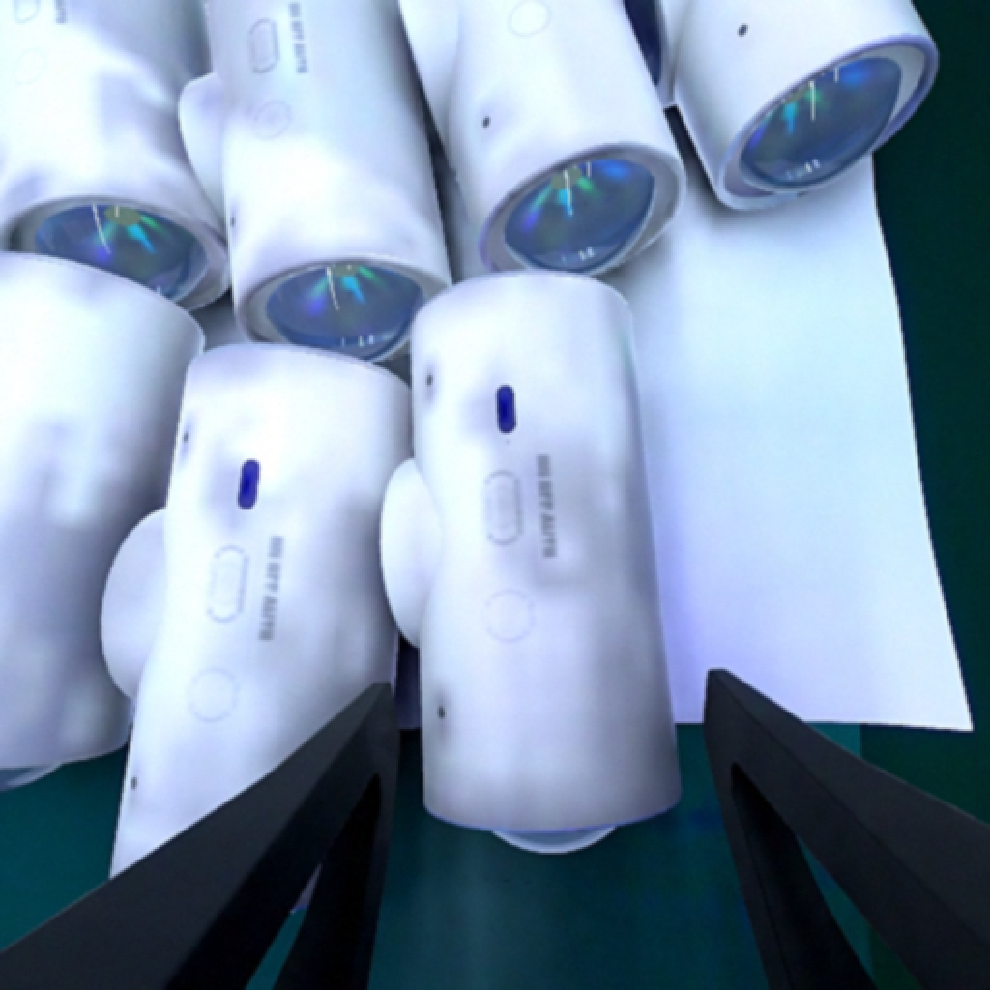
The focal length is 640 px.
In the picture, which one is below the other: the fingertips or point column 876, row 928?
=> point column 876, row 928
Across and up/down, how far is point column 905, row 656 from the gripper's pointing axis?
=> 8.3 centimetres right and 1.5 centimetres down
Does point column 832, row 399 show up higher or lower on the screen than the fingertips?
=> higher
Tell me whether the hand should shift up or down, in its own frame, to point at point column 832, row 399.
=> up
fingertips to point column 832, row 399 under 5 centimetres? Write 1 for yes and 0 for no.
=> 0
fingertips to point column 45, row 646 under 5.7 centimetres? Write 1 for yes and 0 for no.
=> 0
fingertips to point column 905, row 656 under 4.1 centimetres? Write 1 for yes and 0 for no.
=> 0
